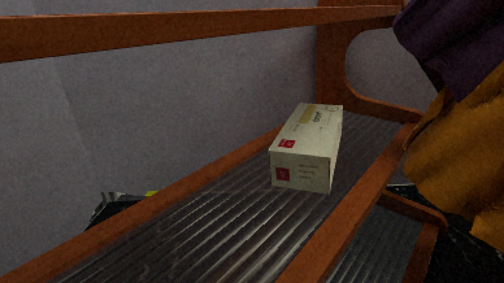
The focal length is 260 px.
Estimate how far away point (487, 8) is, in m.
0.179
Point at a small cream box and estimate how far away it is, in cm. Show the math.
Position in the image: (300, 160)
Edges: (274, 140), (337, 150)
Size in pixels = sqrt((337 - 274)^2 + (150 - 140)^2) = 64 px
Physical size: about 5.4 cm
Depth = focal length * physical size / size in pixels = 260 * 5.4 / 64 = 21.9 cm
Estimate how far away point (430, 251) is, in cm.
30.4
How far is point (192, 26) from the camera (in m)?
0.097
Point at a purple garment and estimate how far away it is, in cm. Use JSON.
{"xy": [453, 52], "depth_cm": 20.4}
